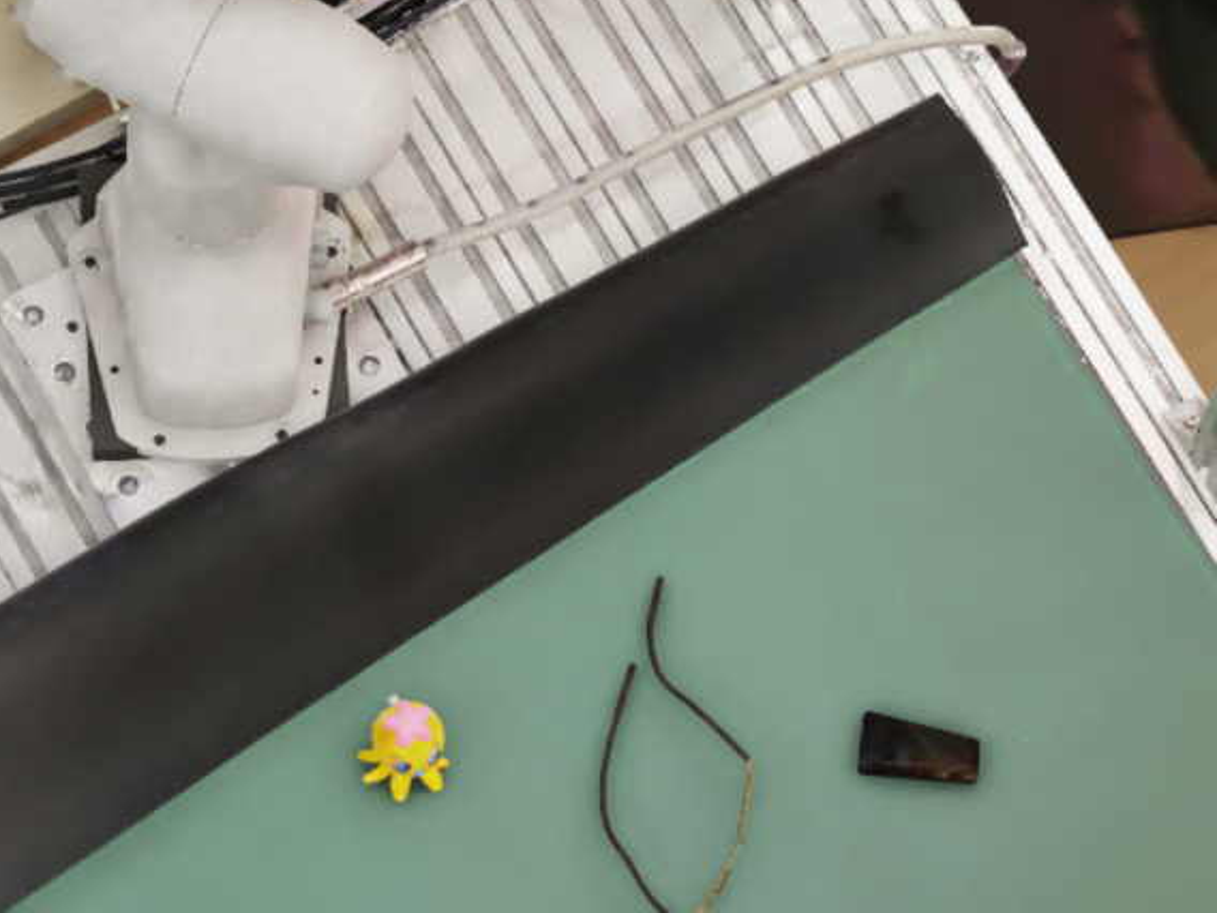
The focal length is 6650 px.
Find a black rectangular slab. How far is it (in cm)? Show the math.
Pixel: (885, 759)
Opposite edges: (859, 743), (979, 754)
Size in pixels = √((979 - 859)² + (754 - 743)²) = 121 px
True size ≈ 7.8 cm
Depth = focal length × true size / size in pixels = 6650 × 7.8 / 121 = 428.7 cm
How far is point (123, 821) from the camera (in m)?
4.294
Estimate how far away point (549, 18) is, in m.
4.513
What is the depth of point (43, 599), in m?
4.298
